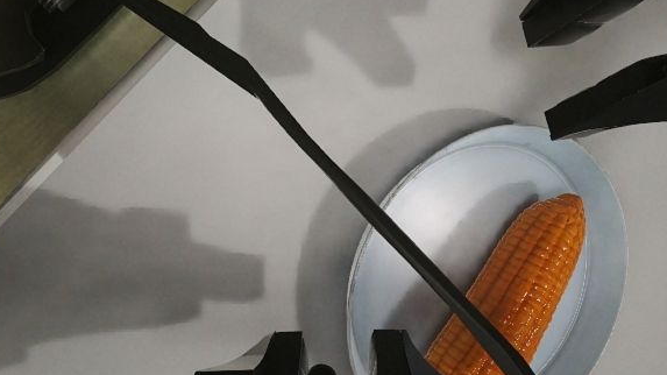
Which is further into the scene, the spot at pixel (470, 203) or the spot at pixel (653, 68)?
The spot at pixel (470, 203)
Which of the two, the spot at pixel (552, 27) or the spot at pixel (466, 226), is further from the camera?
The spot at pixel (466, 226)
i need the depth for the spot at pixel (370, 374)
0.188 meters
